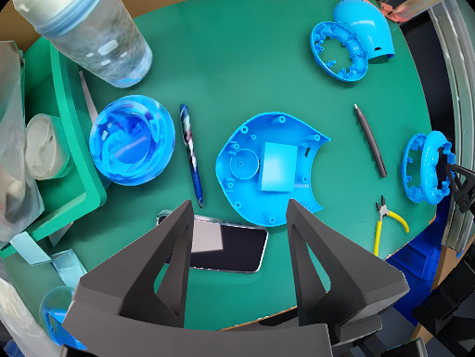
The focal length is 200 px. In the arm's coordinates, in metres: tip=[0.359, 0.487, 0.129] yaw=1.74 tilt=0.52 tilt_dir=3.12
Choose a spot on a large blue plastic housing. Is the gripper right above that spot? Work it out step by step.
Large blue plastic housing: pixel (277, 186)
Going straight down, the gripper lands at: (227, 179)
Error right in the image ~ 0.068 m
Error up in the image ~ -0.013 m
Image right, in the arm's axes = (cos(yaw), sin(yaw)) = (cos(1.74), sin(1.74)) = (-0.168, 0.986)
Image up, in the arm's axes = (-sin(yaw), cos(yaw)) = (-0.986, -0.168)
Move = error right * image right + error up * image up = 0.068 * (-0.168, 0.986) + (-0.013) * (-0.986, -0.168) = (0.001, 0.069) m
Goal = tip + move = (0.359, 0.487) + (0.001, 0.069) = (0.360, 0.556) m
Distance to move = sqrt(0.001**2 + 0.069**2) = 0.069 m
Lined up (within 0.02 m)? 0.069 >= 0.02, so no
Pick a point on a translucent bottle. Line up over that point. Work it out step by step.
Translucent bottle: pixel (102, 55)
Going straight down, the gripper lands at: (227, 179)
Error right in the image ~ -0.125 m
Error up in the image ~ 0.131 m
Image right, in the arm's axes = (cos(yaw), sin(yaw)) = (cos(1.74), sin(1.74)) = (-0.168, 0.986)
Image up, in the arm's axes = (-sin(yaw), cos(yaw)) = (-0.986, -0.168)
Move = error right * image right + error up * image up = -0.125 * (-0.168, 0.986) + 0.131 * (-0.986, -0.168) = (-0.108, -0.145) m
Goal = tip + move = (0.359, 0.487) + (-0.108, -0.145) = (0.251, 0.342) m
Distance to move = sqrt((-0.108)**2 + (-0.145)**2) = 0.181 m
Lined up to begin with (within 0.02 m)? 0.181 >= 0.02, so no
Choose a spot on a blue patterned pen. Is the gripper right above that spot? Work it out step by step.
Blue patterned pen: pixel (186, 132)
Going straight down, the gripper lands at: (227, 179)
Error right in the image ~ -0.052 m
Error up in the image ~ 0.060 m
Image right, in the arm's axes = (cos(yaw), sin(yaw)) = (cos(1.74), sin(1.74)) = (-0.168, 0.986)
Image up, in the arm's axes = (-sin(yaw), cos(yaw)) = (-0.986, -0.168)
Move = error right * image right + error up * image up = -0.052 * (-0.168, 0.986) + 0.060 * (-0.986, -0.168) = (-0.050, -0.061) m
Goal = tip + move = (0.359, 0.487) + (-0.050, -0.061) = (0.309, 0.426) m
Distance to move = sqrt((-0.050)**2 + (-0.061)**2) = 0.079 m
Lined up (within 0.02 m)? 0.079 >= 0.02, so no
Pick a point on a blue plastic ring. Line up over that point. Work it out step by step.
Blue plastic ring: pixel (429, 161)
Going straight down, the gripper lands at: (227, 179)
Error right in the image ~ 0.340 m
Error up in the image ~ 0.029 m
Image right, in the arm's axes = (cos(yaw), sin(yaw)) = (cos(1.74), sin(1.74)) = (-0.168, 0.986)
Image up, in the arm's axes = (-sin(yaw), cos(yaw)) = (-0.986, -0.168)
Move = error right * image right + error up * image up = 0.340 * (-0.168, 0.986) + 0.029 * (-0.986, -0.168) = (-0.086, 0.330) m
Goal = tip + move = (0.359, 0.487) + (-0.086, 0.330) = (0.273, 0.817) m
Distance to move = sqrt((-0.086)**2 + 0.330**2) = 0.341 m
Lined up to begin with (within 0.02 m)? 0.341 >= 0.02, so no
